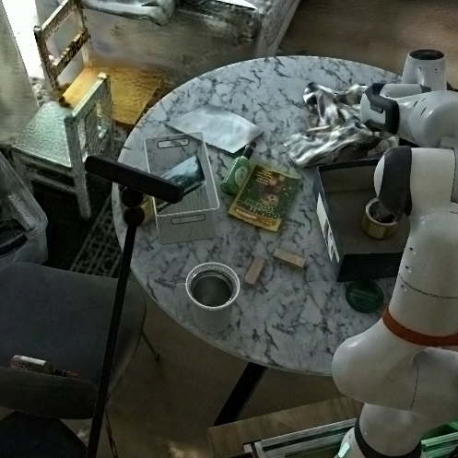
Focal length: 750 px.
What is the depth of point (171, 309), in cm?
174.3
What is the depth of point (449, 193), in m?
1.124
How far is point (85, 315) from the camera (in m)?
2.079
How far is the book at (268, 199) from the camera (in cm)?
194.1
